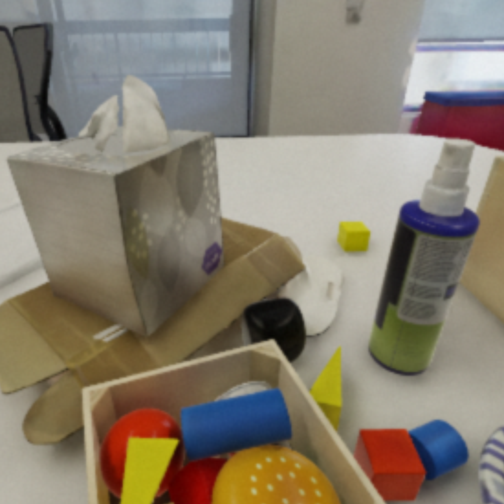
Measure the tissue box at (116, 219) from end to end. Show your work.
True span: about 17.2 cm
Edges: (44, 269), (216, 152)
Span in the image = sqrt((216 - 44)^2 + (269 - 152)^2) = 208 px
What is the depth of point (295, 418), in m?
0.252
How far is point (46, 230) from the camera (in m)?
0.298
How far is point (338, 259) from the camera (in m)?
0.485
